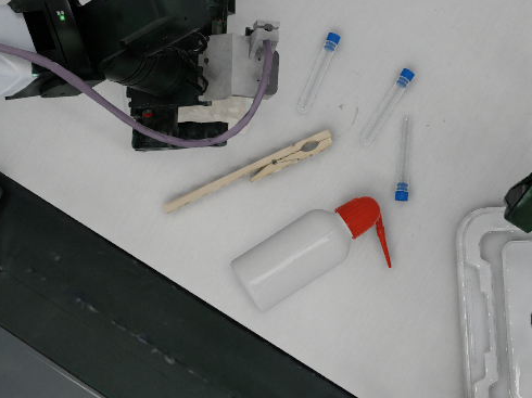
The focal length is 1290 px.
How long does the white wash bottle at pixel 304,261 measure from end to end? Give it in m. 0.11 m
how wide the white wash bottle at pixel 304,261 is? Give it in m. 0.06 m
